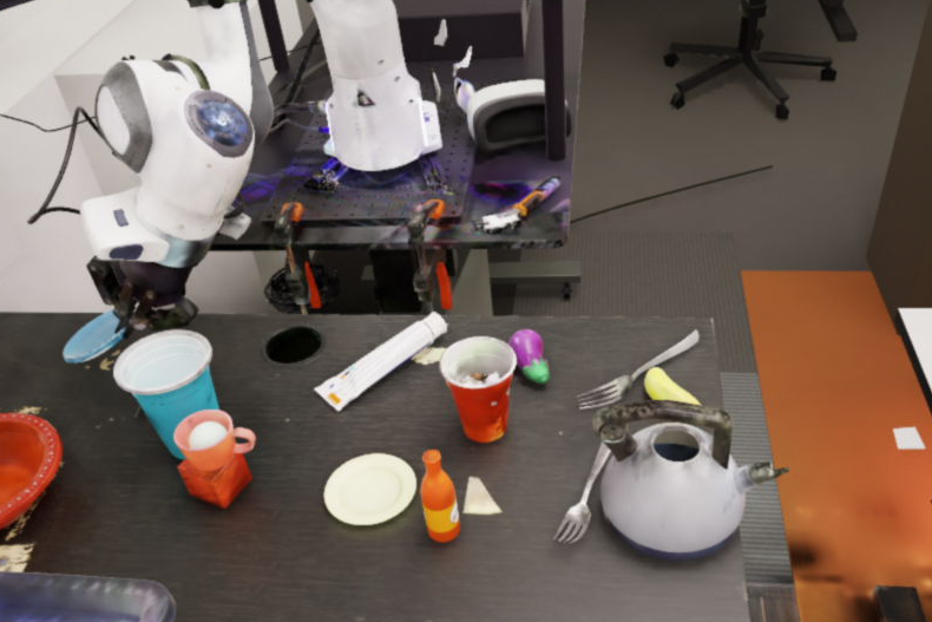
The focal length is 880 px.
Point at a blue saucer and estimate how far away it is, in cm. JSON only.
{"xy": [91, 334], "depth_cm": 110.3}
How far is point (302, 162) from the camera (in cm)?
143.8
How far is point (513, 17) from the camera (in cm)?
166.7
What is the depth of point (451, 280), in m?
1.553
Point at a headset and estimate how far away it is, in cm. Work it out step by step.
Pixel: (491, 128)
Edge pixels: (500, 84), (500, 149)
Size in pixels = 149 - 84 = 65 px
Actual size: about 10.6 cm
Depth = focal length * actual size / size in pixels = 880 * 10.6 / 65 = 143.5 cm
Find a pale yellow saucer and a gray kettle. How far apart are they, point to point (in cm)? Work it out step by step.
Pale yellow saucer: at (367, 498), depth: about 91.7 cm
Gray kettle: at (689, 504), depth: about 80.2 cm
Offset in the image plane: about 31.1 cm
Depth offset = 91.7 - 80.2 = 11.5 cm
Distance = sqrt(offset in the image plane^2 + depth offset^2) = sqrt(31.1^2 + 11.5^2) = 33.2 cm
